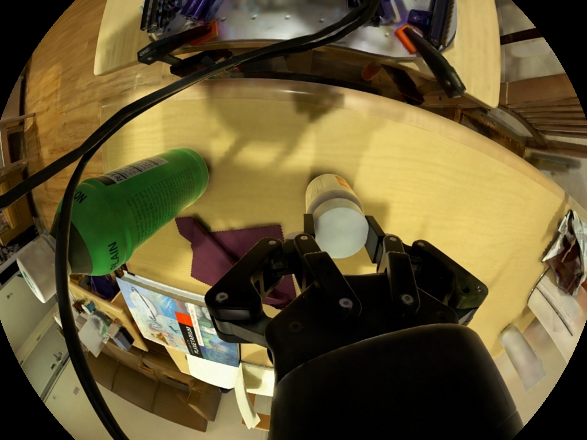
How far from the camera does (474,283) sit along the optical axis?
78 millimetres

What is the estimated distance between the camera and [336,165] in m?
0.223

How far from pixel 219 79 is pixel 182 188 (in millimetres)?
133

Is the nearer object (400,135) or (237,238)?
(400,135)

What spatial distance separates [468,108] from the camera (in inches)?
16.65

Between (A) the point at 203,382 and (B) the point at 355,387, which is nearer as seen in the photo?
(B) the point at 355,387

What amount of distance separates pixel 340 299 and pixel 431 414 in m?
0.055

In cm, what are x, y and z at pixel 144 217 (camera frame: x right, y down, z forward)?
(-10.2, -0.1, 12.2)

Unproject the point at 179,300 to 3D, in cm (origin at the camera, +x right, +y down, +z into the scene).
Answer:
(-18.2, 12.8, 29.1)

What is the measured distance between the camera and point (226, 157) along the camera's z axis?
0.224 metres

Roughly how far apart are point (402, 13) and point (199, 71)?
0.874 ft

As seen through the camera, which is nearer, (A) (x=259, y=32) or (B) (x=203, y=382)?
(A) (x=259, y=32)

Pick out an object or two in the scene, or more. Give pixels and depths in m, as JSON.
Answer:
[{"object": "blue book", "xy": [176, 312], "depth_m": 0.305}]

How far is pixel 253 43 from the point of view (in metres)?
0.197

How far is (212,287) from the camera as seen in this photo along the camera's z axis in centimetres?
8.3

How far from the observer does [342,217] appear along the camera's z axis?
5.84 inches

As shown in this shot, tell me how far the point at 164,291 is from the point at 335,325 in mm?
347

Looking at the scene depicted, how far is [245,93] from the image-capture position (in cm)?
19.3
